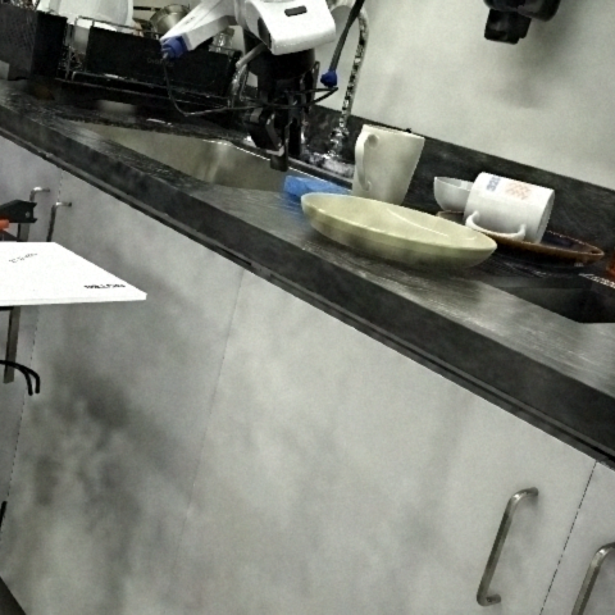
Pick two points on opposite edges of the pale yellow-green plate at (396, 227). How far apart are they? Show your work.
True size ≈ 20.8 cm
Edge pixels: (302, 209), (489, 256)
Size in pixels = √((489 − 302)² + (256 − 209)²) = 193 px
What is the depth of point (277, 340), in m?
1.003
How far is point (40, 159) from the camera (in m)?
1.467
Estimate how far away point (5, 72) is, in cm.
198.7
